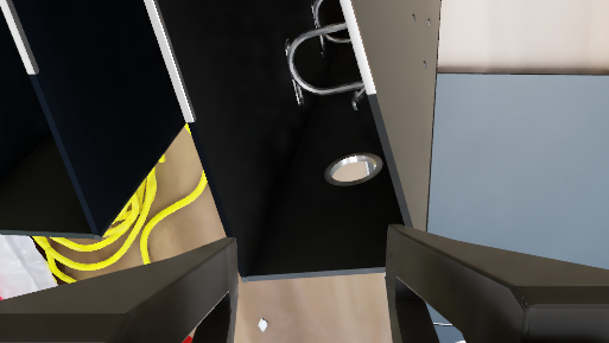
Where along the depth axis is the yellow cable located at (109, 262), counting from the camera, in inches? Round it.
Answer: 26 inches.
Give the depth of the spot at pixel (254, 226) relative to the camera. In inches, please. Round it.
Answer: 10 inches.
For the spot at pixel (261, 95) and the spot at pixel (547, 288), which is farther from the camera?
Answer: The spot at pixel (261, 95).
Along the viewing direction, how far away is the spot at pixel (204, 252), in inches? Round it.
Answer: 4 inches.
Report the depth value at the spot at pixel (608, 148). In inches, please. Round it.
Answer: 19 inches.
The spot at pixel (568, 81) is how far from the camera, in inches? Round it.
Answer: 18 inches.
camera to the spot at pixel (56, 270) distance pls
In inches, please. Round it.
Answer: 27 inches.
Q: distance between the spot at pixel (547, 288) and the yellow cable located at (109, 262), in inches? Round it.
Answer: 26 inches.
